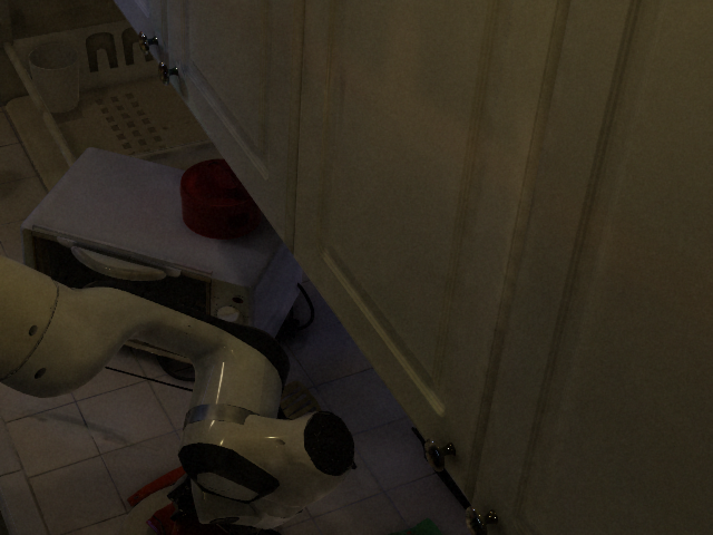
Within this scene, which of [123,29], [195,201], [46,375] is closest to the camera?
[46,375]

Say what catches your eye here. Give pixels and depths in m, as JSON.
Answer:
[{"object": "spatula", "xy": [289, 389], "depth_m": 1.847}]

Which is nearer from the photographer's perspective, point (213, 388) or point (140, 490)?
point (213, 388)

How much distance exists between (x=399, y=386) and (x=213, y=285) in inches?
24.85

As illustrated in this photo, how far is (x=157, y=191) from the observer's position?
1914 mm

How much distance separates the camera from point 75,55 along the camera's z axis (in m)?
2.360

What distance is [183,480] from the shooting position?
150.4 cm

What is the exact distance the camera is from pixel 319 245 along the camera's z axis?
1.303 m

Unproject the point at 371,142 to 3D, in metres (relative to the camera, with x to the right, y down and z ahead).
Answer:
(0.013, -0.111, 1.123)

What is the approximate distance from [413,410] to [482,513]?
0.133m

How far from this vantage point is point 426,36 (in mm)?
985

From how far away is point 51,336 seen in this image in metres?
1.178

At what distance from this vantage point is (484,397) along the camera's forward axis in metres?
1.054

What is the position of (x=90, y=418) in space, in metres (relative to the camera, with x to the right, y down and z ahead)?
(-0.384, 0.218, 1.825)

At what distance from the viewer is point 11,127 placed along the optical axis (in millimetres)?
2368

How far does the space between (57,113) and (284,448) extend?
129.5 centimetres

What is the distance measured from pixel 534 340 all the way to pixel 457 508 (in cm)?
84.8

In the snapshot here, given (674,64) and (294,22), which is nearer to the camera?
(674,64)
